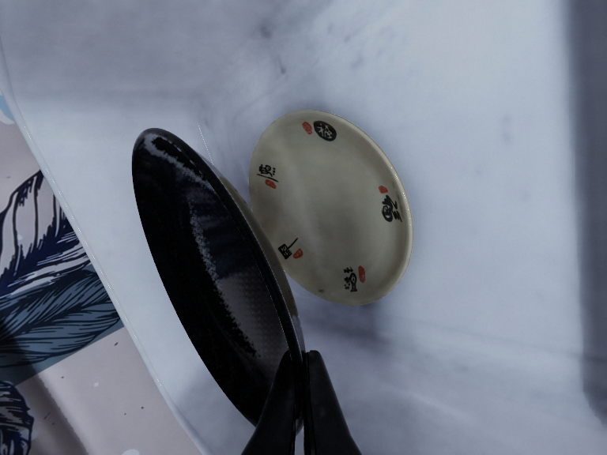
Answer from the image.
Seen from the camera, which is farther off, the cream plate at 324,167 or the black plate at 239,333?
the cream plate
which of the spot at 349,224 and the spot at 363,325 does the camera see from farther away
the spot at 363,325
If you measured straight from the black plate at 239,333 to the cream plate at 324,167 with a ruler, what would you get? (in cm)
approximately 12.5 cm
does the spot at 412,411 sit closer to the lens than the spot at 556,349 does
no
the depth at the spot at 597,67? (in cm)
approximately 10.1 cm
I need to know which is nearer the camera, the spot at 204,419 or the spot at 248,321.
the spot at 248,321
From the spot at 248,321, how far is the spot at 597,67? (in cm)
approximately 17.9 cm
